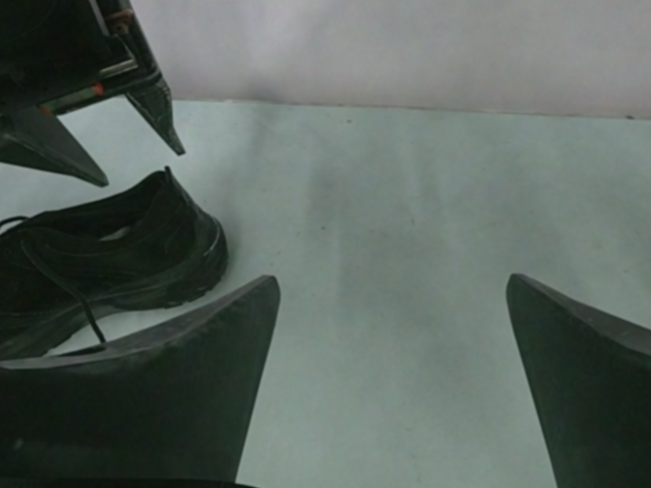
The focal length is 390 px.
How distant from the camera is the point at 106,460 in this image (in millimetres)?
76

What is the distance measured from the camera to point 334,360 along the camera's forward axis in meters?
0.364

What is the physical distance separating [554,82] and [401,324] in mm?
484

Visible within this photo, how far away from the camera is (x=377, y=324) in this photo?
38.0cm

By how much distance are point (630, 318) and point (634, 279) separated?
0.181 feet

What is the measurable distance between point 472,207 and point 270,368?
0.293 m

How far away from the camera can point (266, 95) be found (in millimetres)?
641

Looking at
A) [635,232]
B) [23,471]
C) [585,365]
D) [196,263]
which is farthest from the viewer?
[635,232]

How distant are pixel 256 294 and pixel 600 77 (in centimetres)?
67.8

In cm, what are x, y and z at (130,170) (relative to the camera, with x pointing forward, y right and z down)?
(53.3, -23.3, -9.4)

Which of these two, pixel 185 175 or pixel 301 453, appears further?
pixel 185 175

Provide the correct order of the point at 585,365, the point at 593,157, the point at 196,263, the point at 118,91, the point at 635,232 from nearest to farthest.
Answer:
the point at 585,365, the point at 118,91, the point at 196,263, the point at 635,232, the point at 593,157

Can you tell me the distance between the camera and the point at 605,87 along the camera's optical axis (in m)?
0.556

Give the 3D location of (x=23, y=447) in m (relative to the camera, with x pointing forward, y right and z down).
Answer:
(0.061, -0.038, 0.026)

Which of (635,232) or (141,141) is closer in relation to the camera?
(635,232)

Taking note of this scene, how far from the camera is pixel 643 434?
6.6 centimetres

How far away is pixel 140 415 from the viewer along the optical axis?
0.084 metres

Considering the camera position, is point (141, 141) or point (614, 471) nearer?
point (614, 471)

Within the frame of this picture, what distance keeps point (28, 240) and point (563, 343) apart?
0.361 metres

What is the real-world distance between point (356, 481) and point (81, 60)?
0.325 meters

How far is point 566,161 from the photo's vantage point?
19.87 inches

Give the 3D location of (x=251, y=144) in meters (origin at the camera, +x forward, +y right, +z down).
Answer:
(0.556, -0.095, -0.140)

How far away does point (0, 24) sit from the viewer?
0.677ft
